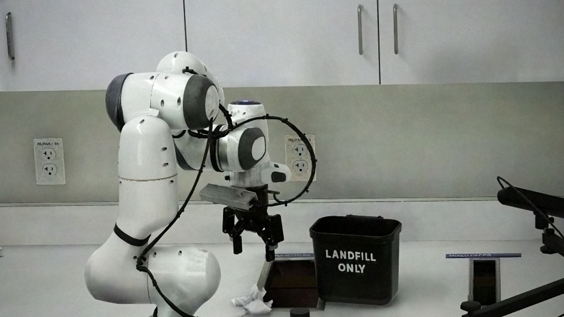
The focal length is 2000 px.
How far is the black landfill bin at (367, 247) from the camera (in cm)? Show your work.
True size ≈ 19.9 cm
Opposite edges: (350, 303), (356, 215)
Apparent size = √((356 - 350)² + (303 - 215)²) = 88 px
Depth = focal length · true size / apparent size = 2000 · 19.9 / 88 = 452.3 cm
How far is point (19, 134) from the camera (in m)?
4.78
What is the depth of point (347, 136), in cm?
470.8
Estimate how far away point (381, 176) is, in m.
4.73
